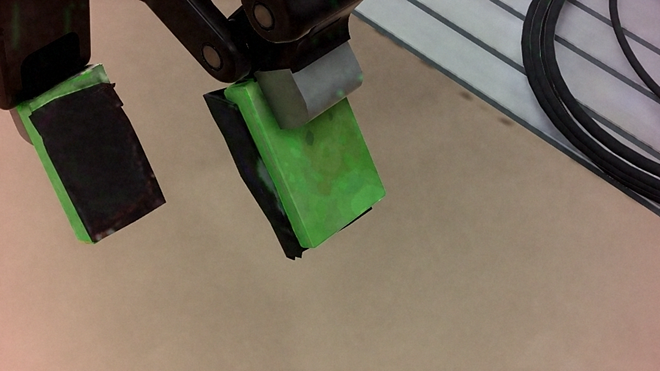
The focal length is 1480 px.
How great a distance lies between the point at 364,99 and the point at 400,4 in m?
0.26

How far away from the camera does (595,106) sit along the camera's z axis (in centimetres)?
69.2

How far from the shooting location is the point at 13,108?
14.02 inches

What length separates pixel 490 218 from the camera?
1.501 ft

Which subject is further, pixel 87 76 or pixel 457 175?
pixel 457 175

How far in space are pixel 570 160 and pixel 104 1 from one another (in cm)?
17.9

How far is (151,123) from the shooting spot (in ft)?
1.60

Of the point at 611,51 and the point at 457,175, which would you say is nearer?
the point at 457,175

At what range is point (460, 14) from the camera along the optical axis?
74.0 centimetres

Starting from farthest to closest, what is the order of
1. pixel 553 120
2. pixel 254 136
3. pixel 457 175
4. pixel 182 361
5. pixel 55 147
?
pixel 553 120
pixel 457 175
pixel 182 361
pixel 55 147
pixel 254 136

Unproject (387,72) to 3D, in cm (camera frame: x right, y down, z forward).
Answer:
(1.9, -3.9, 50.5)

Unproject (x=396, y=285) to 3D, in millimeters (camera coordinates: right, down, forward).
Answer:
(20, 30, 439)

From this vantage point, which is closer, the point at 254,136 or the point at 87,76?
the point at 254,136

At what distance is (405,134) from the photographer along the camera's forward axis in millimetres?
484

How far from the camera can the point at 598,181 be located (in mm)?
468

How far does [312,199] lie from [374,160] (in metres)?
0.18

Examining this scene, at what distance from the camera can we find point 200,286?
440 mm

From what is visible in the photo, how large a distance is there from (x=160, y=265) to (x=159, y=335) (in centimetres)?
2.7

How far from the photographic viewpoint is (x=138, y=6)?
53.2 cm

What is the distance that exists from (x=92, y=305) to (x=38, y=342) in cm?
2.0

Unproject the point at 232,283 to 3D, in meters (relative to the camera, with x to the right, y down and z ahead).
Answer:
(-0.029, 0.029, 0.440)

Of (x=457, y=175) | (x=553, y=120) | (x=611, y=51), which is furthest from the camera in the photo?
(x=611, y=51)

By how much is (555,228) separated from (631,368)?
55mm
